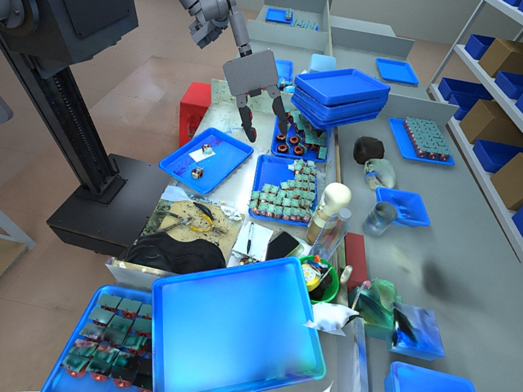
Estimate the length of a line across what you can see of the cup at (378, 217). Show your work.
Real span ≈ 12.6 cm
Edges: (366, 232), (391, 204)
Span in the image = √((391 - 366)² + (232 - 204)²) = 38 px
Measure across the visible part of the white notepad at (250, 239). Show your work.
Real span ≈ 9.8 cm
Edges: (240, 234), (266, 246)
Span in the image = √((266 - 240)² + (246 - 234)²) = 29 px
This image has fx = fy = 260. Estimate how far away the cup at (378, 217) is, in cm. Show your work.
Depth = focal length × real span / span in the image = 260 × 12.6 / 38 = 86.2 cm
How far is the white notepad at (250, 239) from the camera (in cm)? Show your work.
Depth = focal length × real span / span in the image = 260 × 9.8 / 29 = 87.9 cm
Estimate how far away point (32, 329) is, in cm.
126.6
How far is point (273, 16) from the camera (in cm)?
241.7
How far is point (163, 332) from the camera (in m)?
0.586
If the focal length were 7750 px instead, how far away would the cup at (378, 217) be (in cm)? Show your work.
Depth = focal length × real span / span in the image = 7750 × 12.6 / 38 = 2569.7 cm
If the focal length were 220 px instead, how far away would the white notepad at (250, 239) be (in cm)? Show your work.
Depth = focal length × real span / span in the image = 220 × 9.8 / 29 = 74.3 cm
